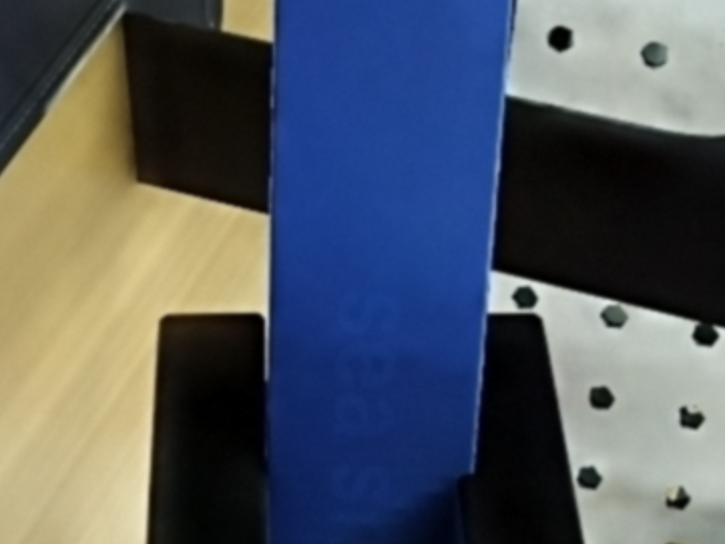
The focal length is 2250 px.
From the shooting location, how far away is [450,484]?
139 mm

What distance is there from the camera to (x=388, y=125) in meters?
0.125

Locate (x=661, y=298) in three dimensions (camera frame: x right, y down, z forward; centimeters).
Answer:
(4.5, 0.4, 34.0)

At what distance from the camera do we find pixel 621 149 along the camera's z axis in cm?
32.6

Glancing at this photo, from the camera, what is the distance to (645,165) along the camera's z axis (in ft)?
1.069

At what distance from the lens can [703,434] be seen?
627mm

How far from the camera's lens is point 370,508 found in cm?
14.0

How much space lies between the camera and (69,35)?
327 millimetres

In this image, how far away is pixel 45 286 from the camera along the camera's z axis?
13.47 inches

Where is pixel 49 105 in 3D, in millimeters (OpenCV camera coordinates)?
(-46, -24, 325)

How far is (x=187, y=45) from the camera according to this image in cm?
34.5
